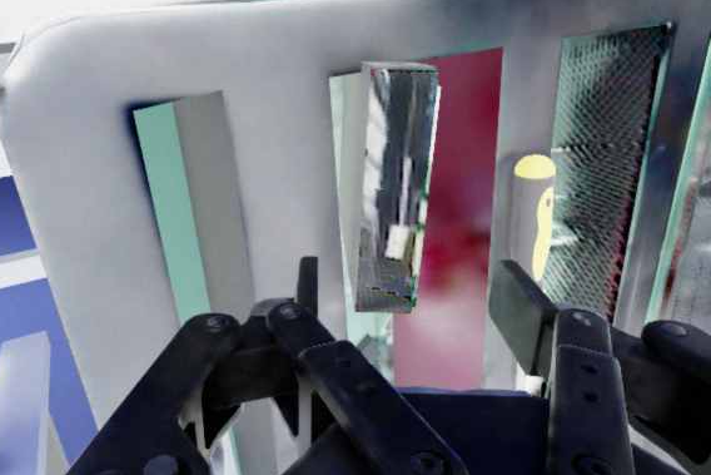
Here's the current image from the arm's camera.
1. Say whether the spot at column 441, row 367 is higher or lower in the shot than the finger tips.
Lower.
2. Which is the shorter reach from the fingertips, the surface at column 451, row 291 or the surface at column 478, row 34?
The surface at column 478, row 34.
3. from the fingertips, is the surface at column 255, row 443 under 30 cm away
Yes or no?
Yes.
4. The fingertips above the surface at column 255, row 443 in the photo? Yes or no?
Yes.
